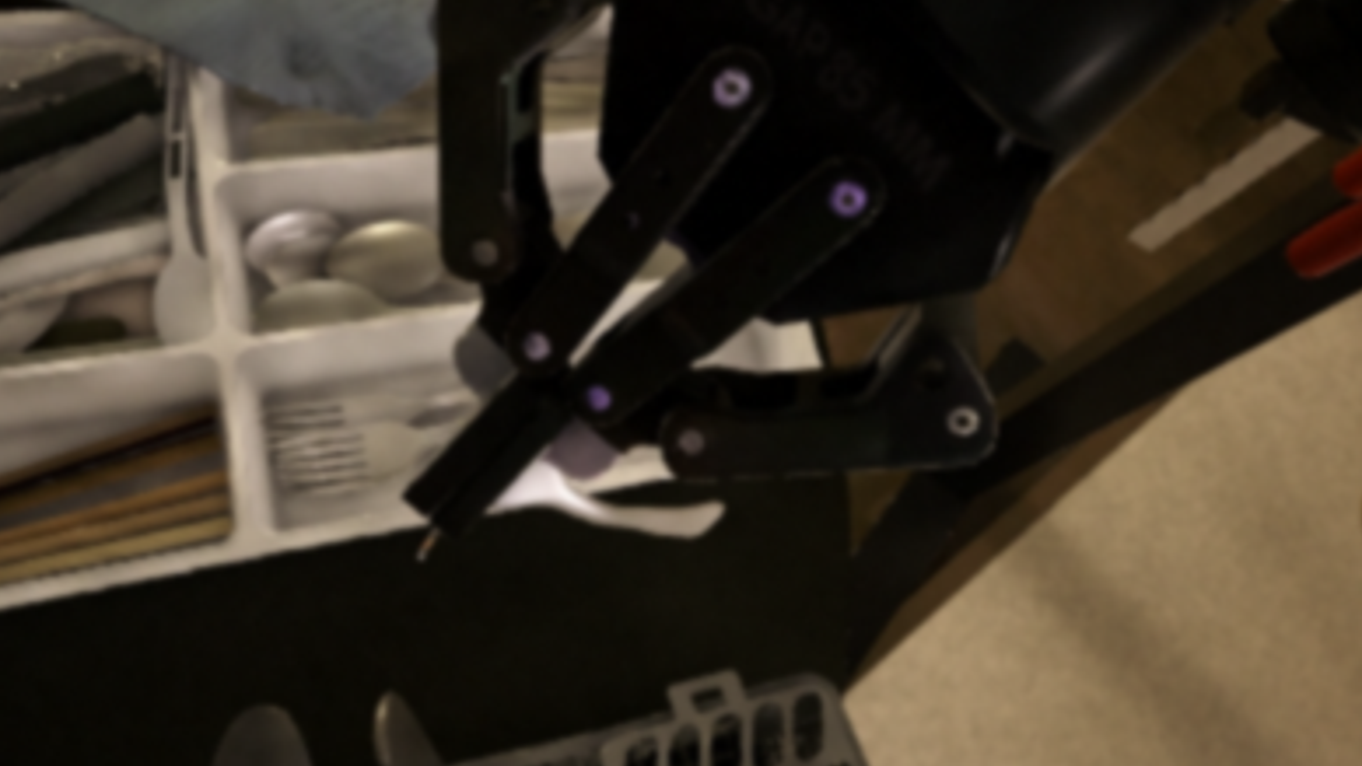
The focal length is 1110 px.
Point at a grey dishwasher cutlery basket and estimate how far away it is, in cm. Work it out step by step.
Pixel: (663, 729)
Endpoints: (487, 759), (864, 759)
Apparent span = 864 − 487 = 377 px
True span ≈ 13.5 cm
Distance = focal length × true span / apparent span = 1110 × 13.5 / 377 = 39.7 cm
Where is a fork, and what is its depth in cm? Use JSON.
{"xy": [386, 452], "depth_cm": 53.7}
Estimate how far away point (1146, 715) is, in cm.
134.9
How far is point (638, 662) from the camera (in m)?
0.53
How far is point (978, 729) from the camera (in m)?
1.30
